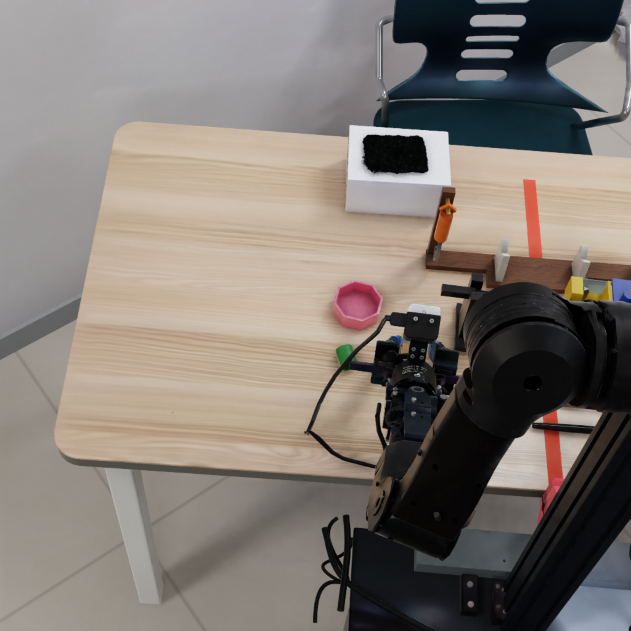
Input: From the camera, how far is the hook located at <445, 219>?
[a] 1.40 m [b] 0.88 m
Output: a
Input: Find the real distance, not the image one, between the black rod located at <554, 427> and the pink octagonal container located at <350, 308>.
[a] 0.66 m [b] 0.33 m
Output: b
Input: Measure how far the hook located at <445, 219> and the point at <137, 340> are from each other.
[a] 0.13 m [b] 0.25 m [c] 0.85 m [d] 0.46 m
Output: d
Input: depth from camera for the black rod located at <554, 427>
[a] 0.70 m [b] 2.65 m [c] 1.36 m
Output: c
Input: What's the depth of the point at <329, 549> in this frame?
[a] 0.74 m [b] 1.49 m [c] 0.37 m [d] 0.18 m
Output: b
